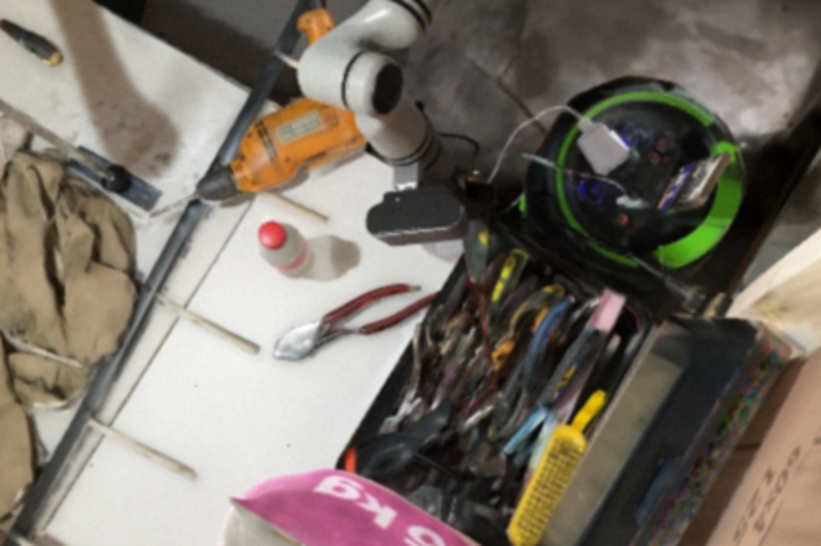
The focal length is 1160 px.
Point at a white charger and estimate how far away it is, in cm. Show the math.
Position in the image: (603, 150)
Opposite edges: (578, 123), (616, 167)
Apparent span = sqrt((616 - 578)^2 + (167 - 123)^2) = 58 px
Actual span ≈ 7.4 cm
Distance from the camera = focal length * actual span / apparent span = 1160 * 7.4 / 58 = 148.0 cm
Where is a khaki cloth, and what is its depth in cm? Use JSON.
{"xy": [37, 310], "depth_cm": 139.8}
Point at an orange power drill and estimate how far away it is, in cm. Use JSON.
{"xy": [293, 147], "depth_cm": 142.7}
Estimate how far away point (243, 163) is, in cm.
142.7
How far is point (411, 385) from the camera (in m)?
1.35
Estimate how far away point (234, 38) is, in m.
2.03
